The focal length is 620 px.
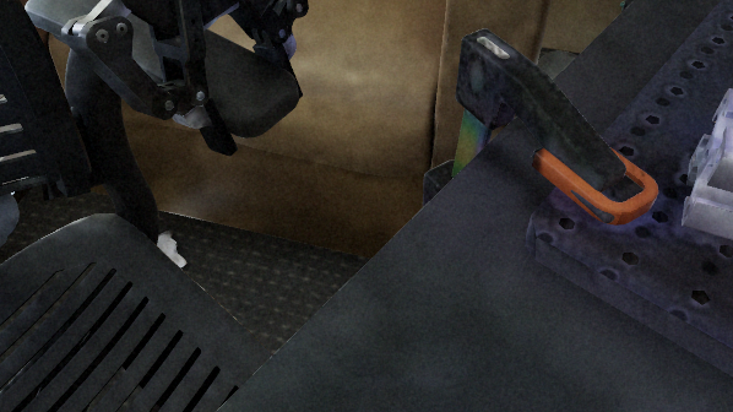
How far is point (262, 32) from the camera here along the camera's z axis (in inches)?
14.24

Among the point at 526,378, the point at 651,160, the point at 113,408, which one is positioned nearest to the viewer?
the point at 526,378

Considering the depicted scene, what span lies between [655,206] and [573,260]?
4.4 cm

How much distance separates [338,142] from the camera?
83.1cm

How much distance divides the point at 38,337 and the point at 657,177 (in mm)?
524

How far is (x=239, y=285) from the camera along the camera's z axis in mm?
1107

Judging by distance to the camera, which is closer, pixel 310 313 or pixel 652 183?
pixel 652 183

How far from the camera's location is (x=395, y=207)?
90.1 centimetres

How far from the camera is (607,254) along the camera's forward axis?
227mm

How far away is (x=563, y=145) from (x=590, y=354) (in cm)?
7.9

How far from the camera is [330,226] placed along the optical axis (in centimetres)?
97.8

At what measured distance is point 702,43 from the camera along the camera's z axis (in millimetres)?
310

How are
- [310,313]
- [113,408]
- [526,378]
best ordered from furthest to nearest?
[310,313]
[113,408]
[526,378]

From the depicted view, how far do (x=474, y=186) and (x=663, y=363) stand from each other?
100 mm

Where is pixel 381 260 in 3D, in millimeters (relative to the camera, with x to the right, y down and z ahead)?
(6, 22, 246)

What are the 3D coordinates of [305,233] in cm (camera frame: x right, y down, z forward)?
(-9.9, 4.5, 101.4)

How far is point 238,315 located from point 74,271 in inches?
19.77

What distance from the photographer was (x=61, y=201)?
1245 mm

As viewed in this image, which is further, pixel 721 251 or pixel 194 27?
pixel 194 27

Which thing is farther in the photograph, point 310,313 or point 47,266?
point 310,313

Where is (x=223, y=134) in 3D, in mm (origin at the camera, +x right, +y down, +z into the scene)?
(-81, -41, 351)

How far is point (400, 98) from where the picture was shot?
2.552 feet

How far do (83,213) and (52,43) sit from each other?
1.448ft
